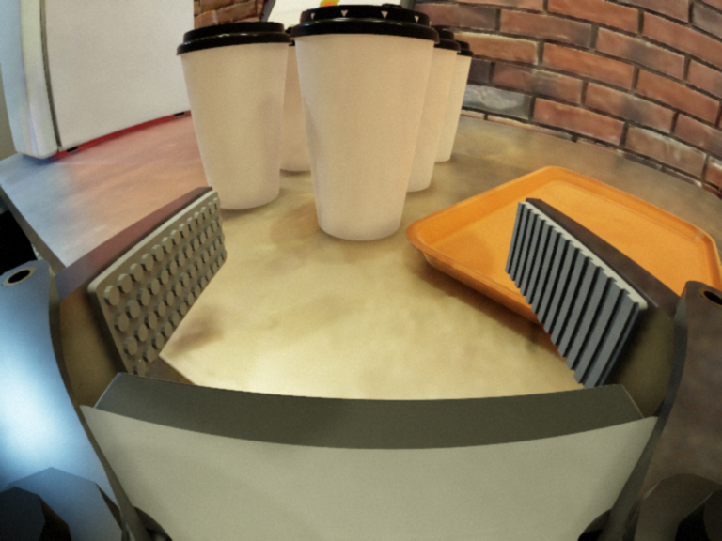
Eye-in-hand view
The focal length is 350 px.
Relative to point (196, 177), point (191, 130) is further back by 9.5 inches.
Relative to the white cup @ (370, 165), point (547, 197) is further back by 4.7 inches.
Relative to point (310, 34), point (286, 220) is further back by 4.0 inches.
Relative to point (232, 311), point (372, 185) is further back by 1.5 inches.
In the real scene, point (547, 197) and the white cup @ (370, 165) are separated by 8.6 inches, point to point.
